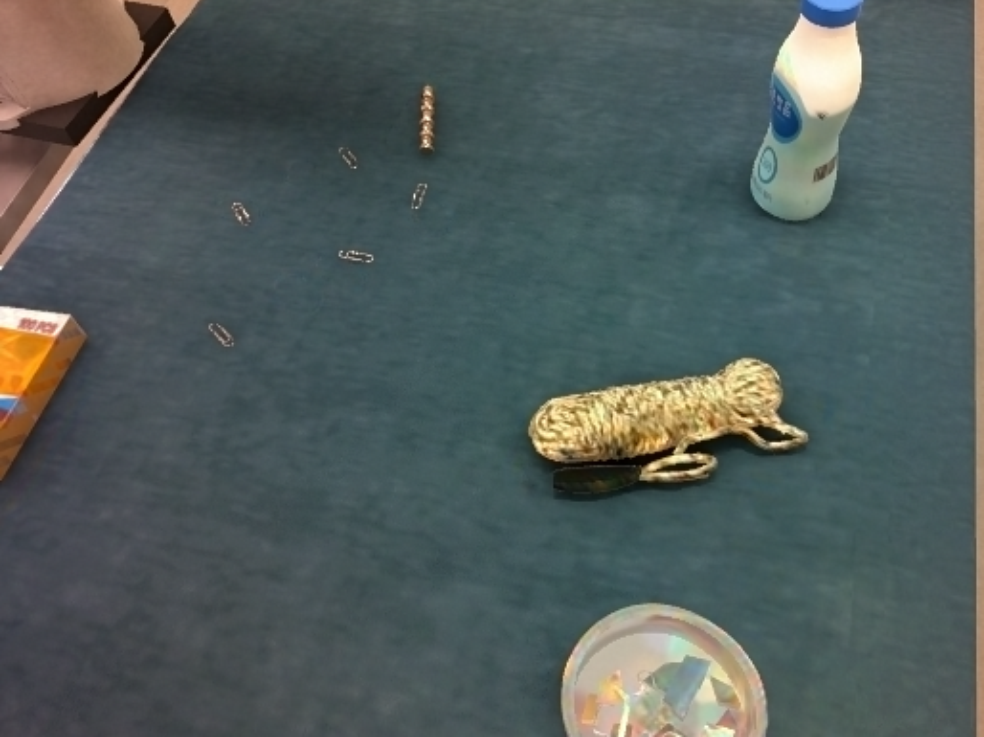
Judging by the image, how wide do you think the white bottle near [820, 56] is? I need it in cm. 5.3
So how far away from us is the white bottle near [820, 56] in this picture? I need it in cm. 63.2
